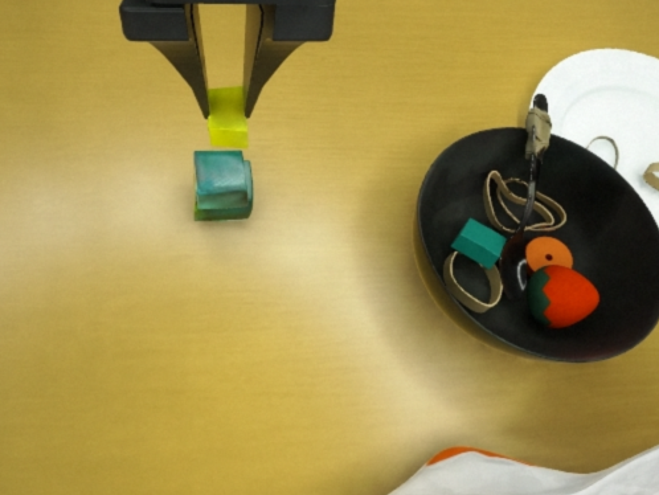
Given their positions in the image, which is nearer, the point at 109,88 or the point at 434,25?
the point at 109,88

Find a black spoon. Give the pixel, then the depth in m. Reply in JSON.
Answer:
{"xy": [512, 260], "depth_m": 0.392}

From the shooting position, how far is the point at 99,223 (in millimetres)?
356

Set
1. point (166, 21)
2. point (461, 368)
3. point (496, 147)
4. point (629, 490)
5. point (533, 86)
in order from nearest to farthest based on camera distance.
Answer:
point (166, 21)
point (629, 490)
point (461, 368)
point (496, 147)
point (533, 86)

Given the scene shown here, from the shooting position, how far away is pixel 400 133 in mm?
440

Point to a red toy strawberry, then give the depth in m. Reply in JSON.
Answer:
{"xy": [555, 283], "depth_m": 0.346}

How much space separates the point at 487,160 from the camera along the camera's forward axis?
395mm

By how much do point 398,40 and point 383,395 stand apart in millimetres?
337

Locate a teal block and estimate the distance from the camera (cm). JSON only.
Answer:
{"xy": [222, 185], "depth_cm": 32.2}

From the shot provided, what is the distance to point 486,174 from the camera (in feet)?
1.32

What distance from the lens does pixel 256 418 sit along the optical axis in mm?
321

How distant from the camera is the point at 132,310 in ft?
1.10

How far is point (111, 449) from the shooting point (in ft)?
0.98

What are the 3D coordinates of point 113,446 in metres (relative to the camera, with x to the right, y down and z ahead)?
(-0.132, 0.121, 0.299)

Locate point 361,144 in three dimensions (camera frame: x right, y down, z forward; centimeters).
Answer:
(2.7, -8.8, 42.7)

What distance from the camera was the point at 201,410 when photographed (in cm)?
31.7

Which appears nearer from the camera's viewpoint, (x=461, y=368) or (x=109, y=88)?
(x=461, y=368)

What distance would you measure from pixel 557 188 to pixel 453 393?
18.1cm

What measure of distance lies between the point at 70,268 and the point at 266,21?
24.5 centimetres

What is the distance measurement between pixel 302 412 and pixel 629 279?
0.25 m
